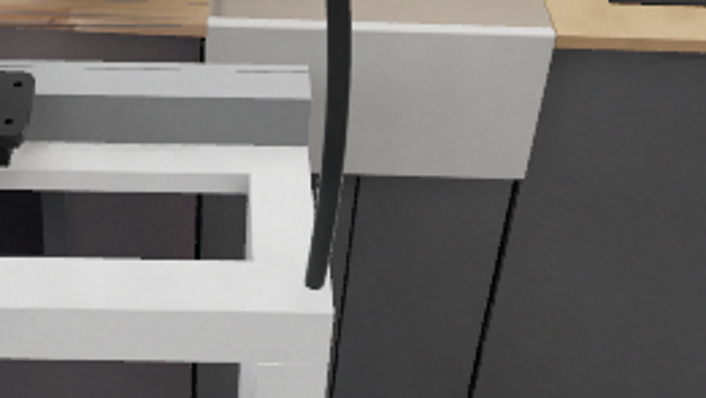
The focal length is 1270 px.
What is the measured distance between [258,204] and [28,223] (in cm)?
33.5

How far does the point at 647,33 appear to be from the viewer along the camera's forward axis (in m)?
0.983

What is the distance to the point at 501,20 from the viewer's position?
981mm

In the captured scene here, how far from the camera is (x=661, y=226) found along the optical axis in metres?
1.130

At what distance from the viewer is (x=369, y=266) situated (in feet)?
3.734

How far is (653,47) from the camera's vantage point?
98.4 centimetres

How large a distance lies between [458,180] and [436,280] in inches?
4.50

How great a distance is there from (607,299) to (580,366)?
8.8 cm

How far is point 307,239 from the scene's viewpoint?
79.3 centimetres

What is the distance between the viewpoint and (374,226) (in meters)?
1.108

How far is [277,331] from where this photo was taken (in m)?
0.694

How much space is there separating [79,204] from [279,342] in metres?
0.422

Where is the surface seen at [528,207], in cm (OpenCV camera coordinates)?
(14.8, 0.6, 110.6)

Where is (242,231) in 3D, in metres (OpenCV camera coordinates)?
(-0.096, 0.028, 1.102)

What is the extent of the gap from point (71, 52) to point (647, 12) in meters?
0.448

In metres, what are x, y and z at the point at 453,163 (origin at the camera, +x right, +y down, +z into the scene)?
(0.080, -0.029, 1.042)

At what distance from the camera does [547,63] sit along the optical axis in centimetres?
98.7

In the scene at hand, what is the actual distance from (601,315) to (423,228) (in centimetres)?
19.9
